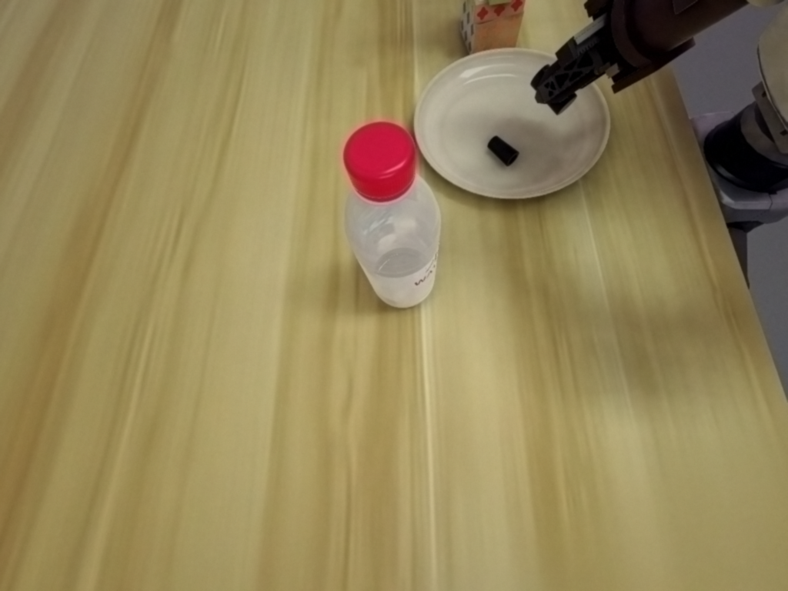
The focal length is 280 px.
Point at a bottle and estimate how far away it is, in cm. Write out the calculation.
Position in the image: (395, 275)
Edge pixels: (352, 250), (440, 232)
Span in pixels = sqrt((440 - 352)**2 + (250 - 232)**2) = 90 px
Real span ~ 5.3 cm
Distance from the camera = focal length * real span / span in pixels = 280 * 5.3 / 90 = 16.5 cm
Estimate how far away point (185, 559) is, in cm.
23.0
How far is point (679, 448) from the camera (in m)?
0.219
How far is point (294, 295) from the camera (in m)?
0.285
